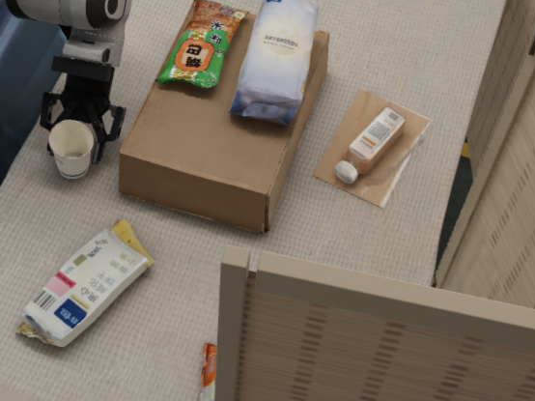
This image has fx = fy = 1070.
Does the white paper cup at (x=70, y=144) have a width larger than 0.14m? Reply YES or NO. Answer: NO.
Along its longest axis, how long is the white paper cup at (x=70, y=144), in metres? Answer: 0.10m.
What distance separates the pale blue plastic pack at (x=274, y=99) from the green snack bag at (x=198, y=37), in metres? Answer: 0.22m.
